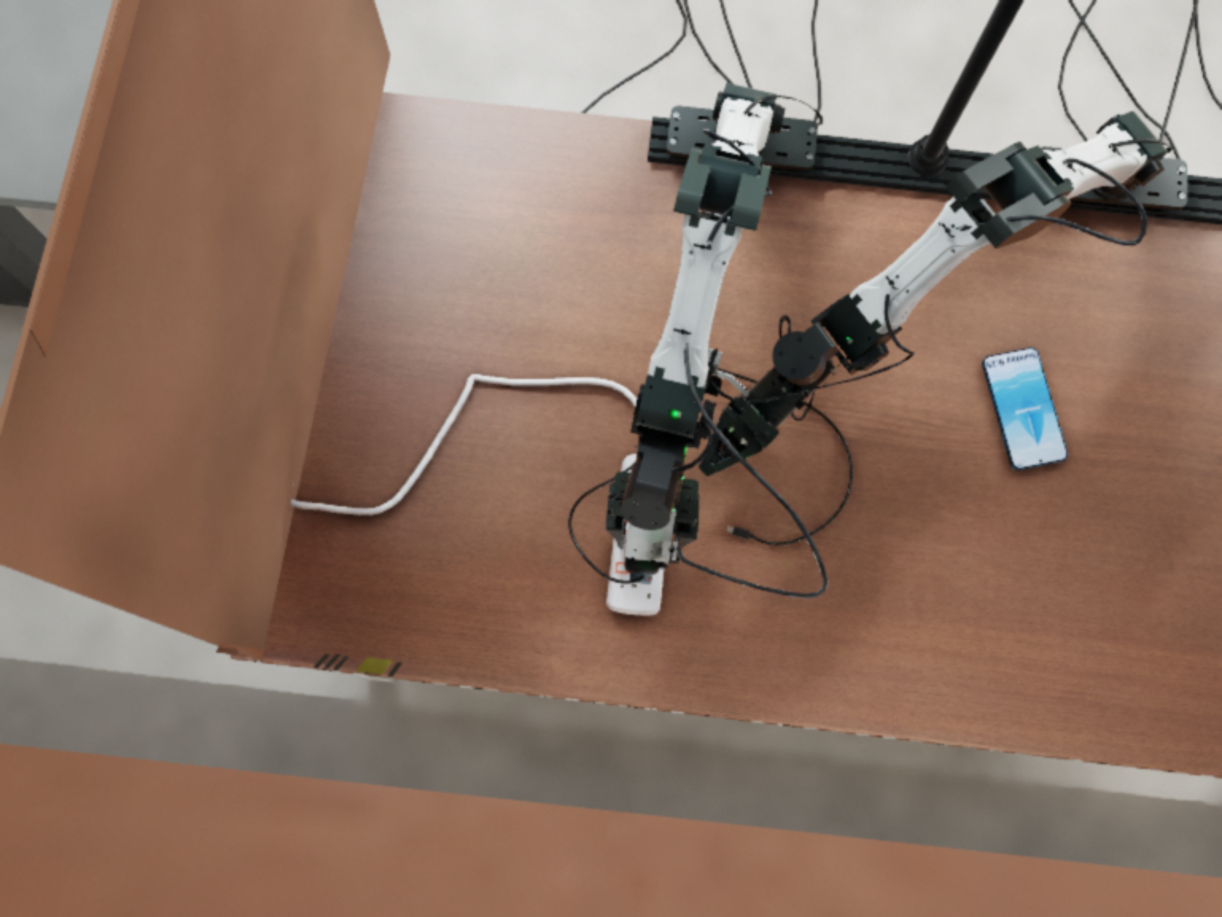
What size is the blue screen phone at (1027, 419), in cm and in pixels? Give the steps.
Physical size ≈ 15.9 cm
Edge pixels: (1008, 351), (1041, 466)
Size in pixels = √((1041 - 1008)² + (466 - 351)²) = 120 px
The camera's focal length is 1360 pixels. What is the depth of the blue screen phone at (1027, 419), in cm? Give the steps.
Distance = focal length × physical size / size in pixels = 1360 × 15.9 / 120 = 180.2 cm
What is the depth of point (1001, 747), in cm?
169.6
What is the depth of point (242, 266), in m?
1.42
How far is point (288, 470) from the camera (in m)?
1.72
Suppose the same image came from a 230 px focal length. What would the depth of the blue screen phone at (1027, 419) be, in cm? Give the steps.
Distance = focal length × physical size / size in pixels = 230 × 15.9 / 120 = 30.5 cm
